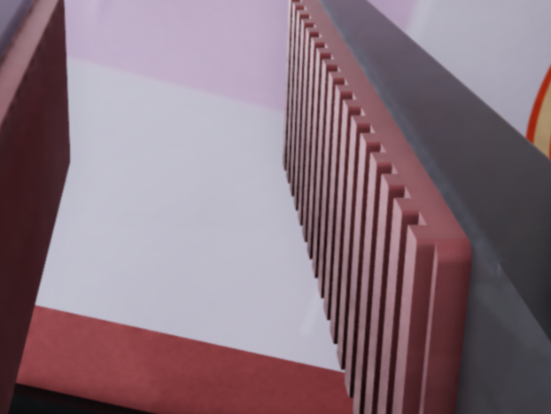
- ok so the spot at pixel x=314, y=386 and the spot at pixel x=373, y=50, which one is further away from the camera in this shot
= spot at pixel x=314, y=386
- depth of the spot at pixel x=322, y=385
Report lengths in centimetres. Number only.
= 67.8
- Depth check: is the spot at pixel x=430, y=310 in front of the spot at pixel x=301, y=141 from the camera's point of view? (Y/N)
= Y
